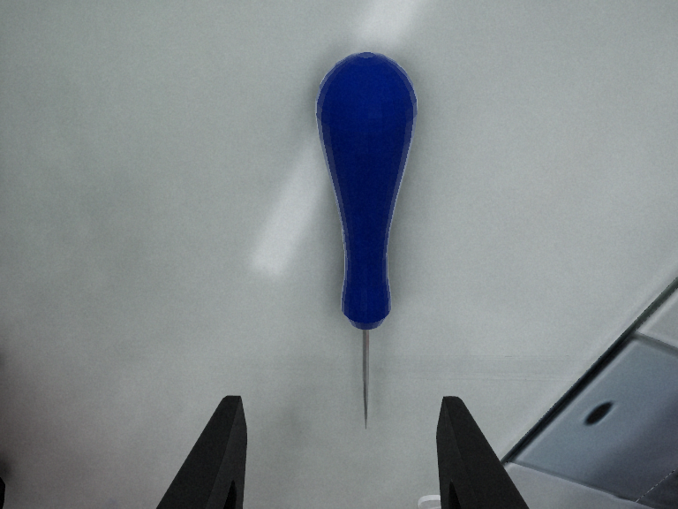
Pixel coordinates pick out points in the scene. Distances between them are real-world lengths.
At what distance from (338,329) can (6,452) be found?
0.413 ft

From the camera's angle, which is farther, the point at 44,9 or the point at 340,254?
the point at 340,254

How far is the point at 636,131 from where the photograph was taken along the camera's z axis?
0.140 meters

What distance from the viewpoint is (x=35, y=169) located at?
14.5 centimetres

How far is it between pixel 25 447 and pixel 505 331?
0.535 feet

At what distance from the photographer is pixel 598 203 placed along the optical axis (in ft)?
0.495

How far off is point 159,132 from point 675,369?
0.534 ft

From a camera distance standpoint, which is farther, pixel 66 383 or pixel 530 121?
pixel 66 383

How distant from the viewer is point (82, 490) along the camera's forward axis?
21.7 cm

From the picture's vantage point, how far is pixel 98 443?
20.2 cm

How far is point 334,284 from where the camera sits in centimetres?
16.5

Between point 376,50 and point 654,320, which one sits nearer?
point 376,50

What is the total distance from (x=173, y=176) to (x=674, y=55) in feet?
0.384

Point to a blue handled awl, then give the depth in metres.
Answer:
(357, 140), 0.119 metres

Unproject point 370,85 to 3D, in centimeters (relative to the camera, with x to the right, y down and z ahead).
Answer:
(0.6, -3.2, 11.5)

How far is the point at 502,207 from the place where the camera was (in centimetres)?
15.1

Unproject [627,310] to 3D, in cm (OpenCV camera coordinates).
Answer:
(8.2, 1.6, 17.0)

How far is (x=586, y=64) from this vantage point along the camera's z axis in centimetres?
13.1
